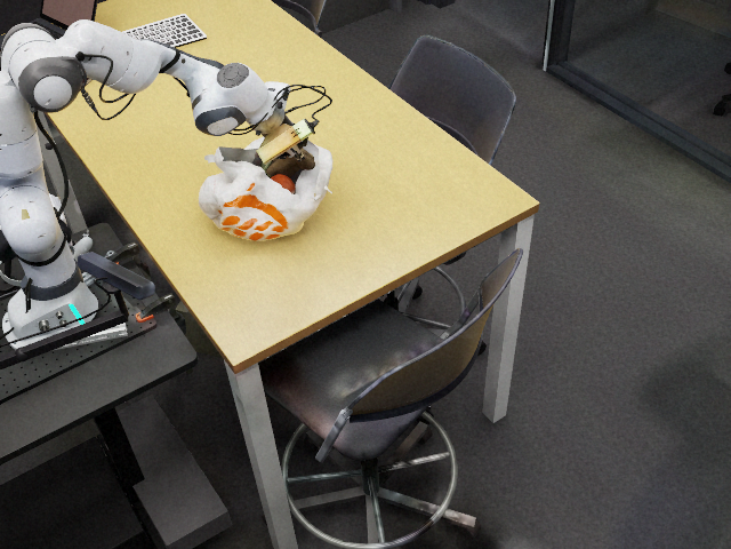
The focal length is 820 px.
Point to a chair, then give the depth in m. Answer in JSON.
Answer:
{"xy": [370, 394], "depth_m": 1.677}

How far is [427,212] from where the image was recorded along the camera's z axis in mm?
2156

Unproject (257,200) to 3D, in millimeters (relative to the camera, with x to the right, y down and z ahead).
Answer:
(-274, -187, 2072)

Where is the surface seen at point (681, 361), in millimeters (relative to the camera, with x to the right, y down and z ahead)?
(1161, 321, 2996)

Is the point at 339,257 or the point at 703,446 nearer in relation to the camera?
the point at 339,257

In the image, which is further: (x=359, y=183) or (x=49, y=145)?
(x=359, y=183)

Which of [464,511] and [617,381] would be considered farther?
[617,381]

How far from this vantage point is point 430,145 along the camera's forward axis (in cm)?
235.8

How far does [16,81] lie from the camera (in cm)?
152.8

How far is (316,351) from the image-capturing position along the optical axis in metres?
2.134

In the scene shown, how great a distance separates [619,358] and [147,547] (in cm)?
177.9

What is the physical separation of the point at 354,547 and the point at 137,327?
0.865 meters

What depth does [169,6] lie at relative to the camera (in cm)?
301.8

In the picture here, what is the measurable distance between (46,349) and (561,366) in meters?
1.965

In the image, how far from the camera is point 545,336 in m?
3.116

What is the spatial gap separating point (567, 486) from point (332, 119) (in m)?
1.400

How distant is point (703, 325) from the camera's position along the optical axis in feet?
10.215

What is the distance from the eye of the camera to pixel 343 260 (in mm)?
2042
